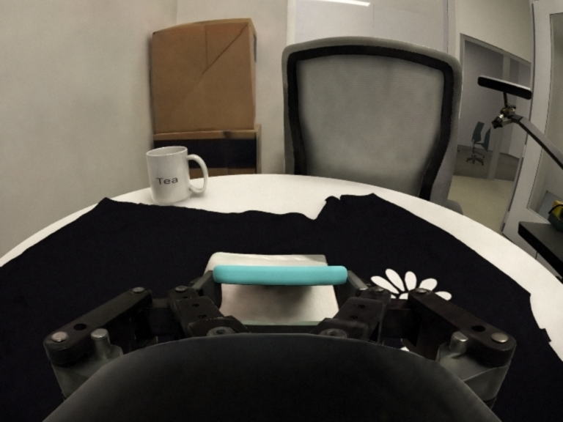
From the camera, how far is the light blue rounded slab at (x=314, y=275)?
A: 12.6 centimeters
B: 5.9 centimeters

A

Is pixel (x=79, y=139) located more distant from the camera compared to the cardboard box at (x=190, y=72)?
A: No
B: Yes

A

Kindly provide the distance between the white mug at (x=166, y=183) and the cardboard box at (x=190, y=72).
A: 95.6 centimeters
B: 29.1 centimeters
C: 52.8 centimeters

A

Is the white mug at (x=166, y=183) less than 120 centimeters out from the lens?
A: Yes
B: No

A

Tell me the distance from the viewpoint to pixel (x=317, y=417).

1.4 centimeters

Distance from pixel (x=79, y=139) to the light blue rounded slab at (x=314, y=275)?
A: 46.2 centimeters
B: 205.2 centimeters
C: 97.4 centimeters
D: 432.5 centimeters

C

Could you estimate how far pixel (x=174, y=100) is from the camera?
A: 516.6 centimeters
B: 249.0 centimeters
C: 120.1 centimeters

C

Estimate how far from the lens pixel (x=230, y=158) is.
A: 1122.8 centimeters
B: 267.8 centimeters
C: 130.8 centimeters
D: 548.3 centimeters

C

